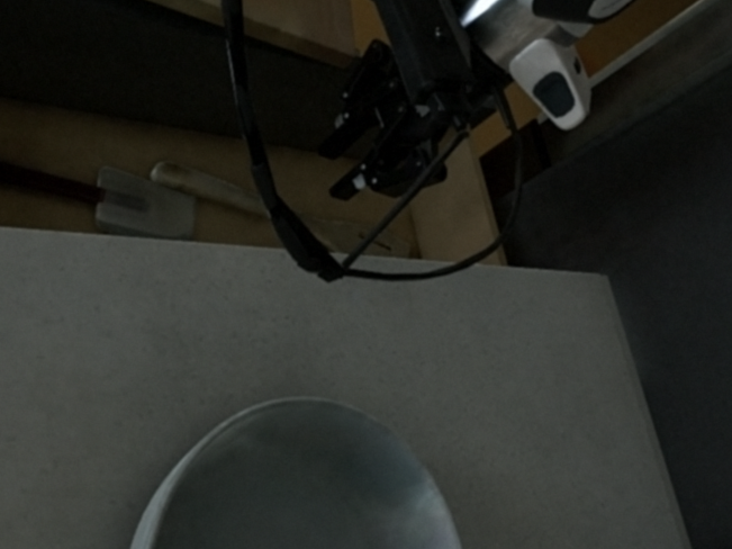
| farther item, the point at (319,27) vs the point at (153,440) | the point at (319,27) |
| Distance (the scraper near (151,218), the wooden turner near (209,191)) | 6.7 cm |
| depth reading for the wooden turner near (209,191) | 69.7 cm |
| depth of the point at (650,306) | 66.6 cm |
